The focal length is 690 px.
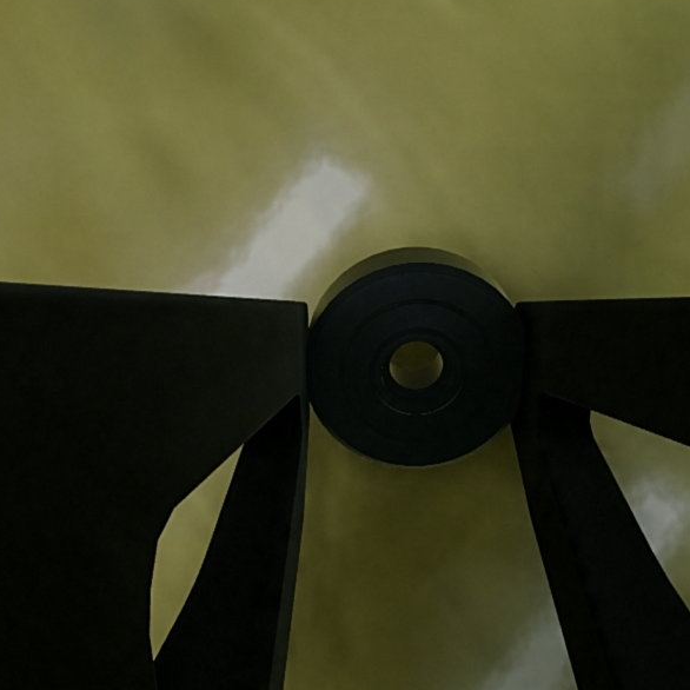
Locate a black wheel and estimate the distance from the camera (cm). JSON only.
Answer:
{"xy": [346, 405], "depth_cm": 8.4}

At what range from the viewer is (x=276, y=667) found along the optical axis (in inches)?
2.45

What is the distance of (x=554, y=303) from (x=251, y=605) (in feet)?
0.13

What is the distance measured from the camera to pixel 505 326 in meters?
0.08

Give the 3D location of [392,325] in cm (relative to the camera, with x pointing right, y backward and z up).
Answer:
(0.6, -8.1, 0.2)

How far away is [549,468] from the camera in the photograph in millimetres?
73

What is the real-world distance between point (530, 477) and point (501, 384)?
1.1cm

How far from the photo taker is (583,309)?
0.06m

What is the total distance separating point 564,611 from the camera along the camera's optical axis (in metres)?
0.07

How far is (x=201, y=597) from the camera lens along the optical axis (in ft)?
0.21

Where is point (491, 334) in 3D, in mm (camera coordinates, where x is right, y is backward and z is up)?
(17, -80, 1)

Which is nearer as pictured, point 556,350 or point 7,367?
point 7,367

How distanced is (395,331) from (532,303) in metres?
0.02

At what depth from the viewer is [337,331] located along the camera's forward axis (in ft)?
0.26

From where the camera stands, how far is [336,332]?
0.08 meters

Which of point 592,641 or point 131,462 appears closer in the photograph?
point 131,462

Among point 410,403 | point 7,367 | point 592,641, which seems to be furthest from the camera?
point 410,403
